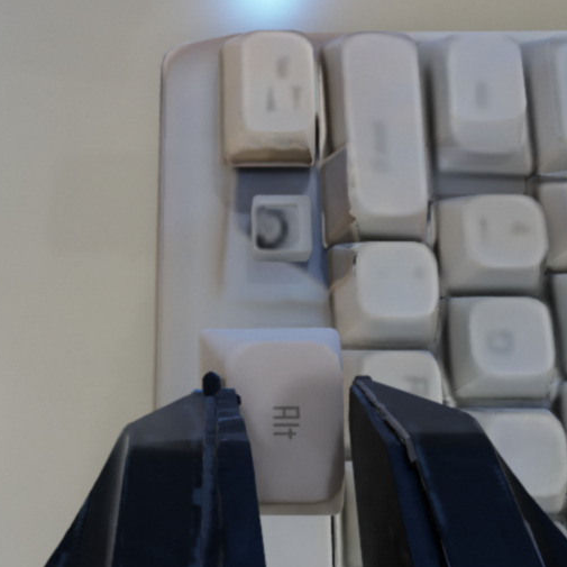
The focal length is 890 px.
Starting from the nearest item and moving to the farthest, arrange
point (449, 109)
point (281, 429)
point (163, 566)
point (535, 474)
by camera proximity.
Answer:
point (163, 566), point (281, 429), point (535, 474), point (449, 109)

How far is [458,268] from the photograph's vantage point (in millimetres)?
157

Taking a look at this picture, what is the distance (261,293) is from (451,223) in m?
0.035

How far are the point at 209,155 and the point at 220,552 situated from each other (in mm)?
117

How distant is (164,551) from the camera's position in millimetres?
61

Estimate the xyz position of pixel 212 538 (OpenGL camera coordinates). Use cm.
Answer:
(-0.5, -1.9, -6.3)

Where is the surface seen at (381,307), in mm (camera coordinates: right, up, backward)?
(16, -4, -150)

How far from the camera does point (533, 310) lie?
15.3cm

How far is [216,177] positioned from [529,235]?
2.22 inches

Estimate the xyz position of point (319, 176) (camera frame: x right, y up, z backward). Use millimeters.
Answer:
(6, 20, -170)

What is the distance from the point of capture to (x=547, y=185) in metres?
0.165

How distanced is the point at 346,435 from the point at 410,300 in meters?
0.025

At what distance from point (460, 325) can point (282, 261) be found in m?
0.033

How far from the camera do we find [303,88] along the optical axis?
16.4 cm

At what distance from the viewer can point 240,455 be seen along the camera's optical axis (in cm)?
7.3

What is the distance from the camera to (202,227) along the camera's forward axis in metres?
0.166

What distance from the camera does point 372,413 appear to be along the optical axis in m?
0.087

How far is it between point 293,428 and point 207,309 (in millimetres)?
59

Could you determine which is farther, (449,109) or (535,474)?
(449,109)

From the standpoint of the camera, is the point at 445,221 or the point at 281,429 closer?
the point at 281,429

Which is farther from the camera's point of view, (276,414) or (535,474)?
(535,474)

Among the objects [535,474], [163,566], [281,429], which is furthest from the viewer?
[535,474]

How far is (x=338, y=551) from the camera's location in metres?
0.142
